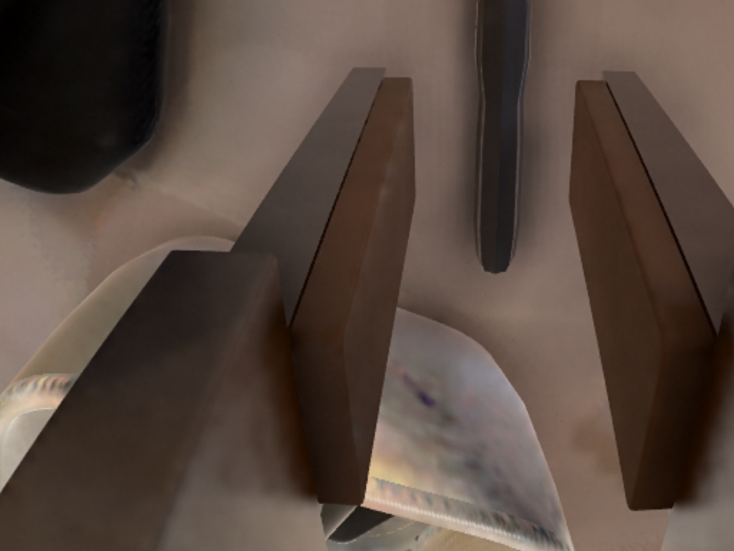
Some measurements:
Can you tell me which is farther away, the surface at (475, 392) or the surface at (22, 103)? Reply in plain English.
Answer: I'd go with the surface at (475, 392).
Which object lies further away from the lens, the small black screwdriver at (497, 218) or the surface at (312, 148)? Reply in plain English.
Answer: The small black screwdriver at (497, 218) is the farther one.
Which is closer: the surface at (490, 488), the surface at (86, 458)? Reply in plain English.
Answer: The surface at (86, 458) is nearer the lens.
